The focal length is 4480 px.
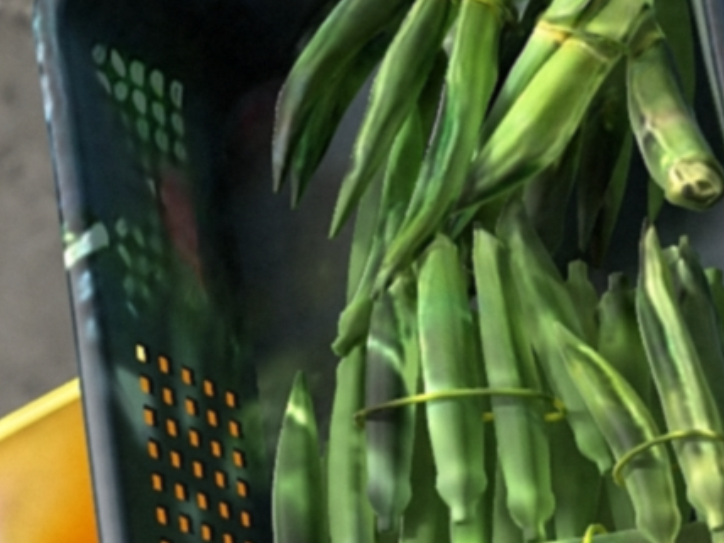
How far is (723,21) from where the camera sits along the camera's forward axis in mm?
1563

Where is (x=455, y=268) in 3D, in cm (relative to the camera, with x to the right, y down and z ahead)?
(3.3, -0.1, 158.0)

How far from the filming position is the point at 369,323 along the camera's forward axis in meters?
1.593

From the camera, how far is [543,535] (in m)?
1.528

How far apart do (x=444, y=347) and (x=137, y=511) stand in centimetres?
12.4

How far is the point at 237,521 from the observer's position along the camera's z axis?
1633 mm

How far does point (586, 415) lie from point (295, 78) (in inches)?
7.21

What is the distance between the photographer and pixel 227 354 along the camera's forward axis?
1.672m

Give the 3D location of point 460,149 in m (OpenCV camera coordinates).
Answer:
(0.035, -0.043, 1.597)

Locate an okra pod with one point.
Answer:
[670,129]

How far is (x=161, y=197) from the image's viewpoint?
167.6 cm

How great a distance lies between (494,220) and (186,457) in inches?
5.54

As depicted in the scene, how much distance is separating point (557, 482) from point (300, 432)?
4.03 inches

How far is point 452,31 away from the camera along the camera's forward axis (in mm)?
1708

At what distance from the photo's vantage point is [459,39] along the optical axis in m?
1.625
